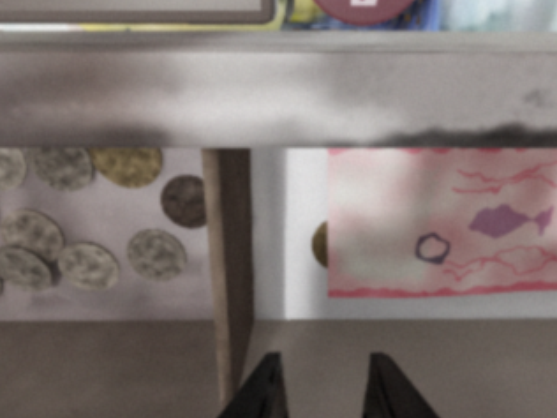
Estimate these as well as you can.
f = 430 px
Tell me if the spot at pixel 381,341 is nearer to the camera than 370 mm.
yes
Camera-to-spot at pixel 136,350 range in mm? Leave out the unit.
177
Along the viewing direction, how far away is the spot at pixel 365,316 in mm? Leave out the unit.
184
Which has the larger distance to the camera, the spot at pixel 314,186 or the spot at pixel 46,283?
spot at pixel 46,283
How far is the spot at pixel 64,238 from where the picture was taken in mm? Leave out the unit.
180
Quick one: depth of the spot at pixel 71,313 in mm? Leave out the unit.
196
